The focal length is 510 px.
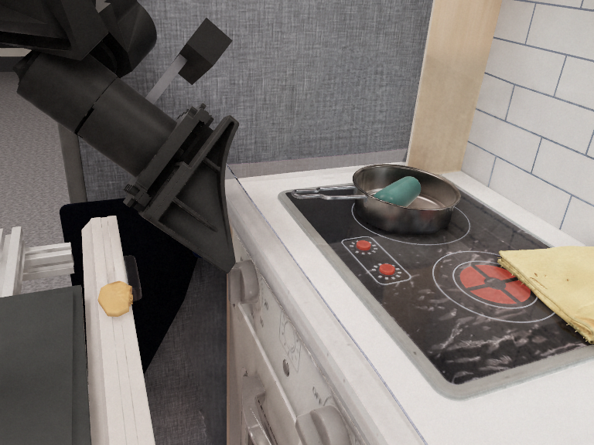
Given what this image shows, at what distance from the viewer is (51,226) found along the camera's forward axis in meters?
1.694

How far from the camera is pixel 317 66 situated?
0.601 metres

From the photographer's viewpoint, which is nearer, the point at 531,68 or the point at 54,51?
the point at 54,51

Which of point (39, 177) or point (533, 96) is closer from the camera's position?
point (533, 96)

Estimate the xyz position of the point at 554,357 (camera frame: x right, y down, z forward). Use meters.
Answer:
(0.158, 0.083, 0.313)

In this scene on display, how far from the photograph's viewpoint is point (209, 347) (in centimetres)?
73.5

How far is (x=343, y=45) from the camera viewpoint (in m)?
0.601

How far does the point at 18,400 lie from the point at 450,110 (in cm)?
46.8

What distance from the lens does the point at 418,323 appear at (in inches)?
13.19

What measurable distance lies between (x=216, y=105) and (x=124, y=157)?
0.666 ft

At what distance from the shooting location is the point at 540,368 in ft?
0.997

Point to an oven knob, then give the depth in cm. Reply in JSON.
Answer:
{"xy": [250, 293], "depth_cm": 45.9}

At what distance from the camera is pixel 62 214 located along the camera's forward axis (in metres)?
0.561

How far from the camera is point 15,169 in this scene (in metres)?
2.083

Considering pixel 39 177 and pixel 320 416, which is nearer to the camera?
pixel 320 416

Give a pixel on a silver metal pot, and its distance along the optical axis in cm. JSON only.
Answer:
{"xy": [385, 216], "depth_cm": 43.5}

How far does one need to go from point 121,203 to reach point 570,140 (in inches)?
18.19

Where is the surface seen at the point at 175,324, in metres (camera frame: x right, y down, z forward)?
(-0.165, 0.139, 0.694)

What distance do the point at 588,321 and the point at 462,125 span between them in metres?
0.286
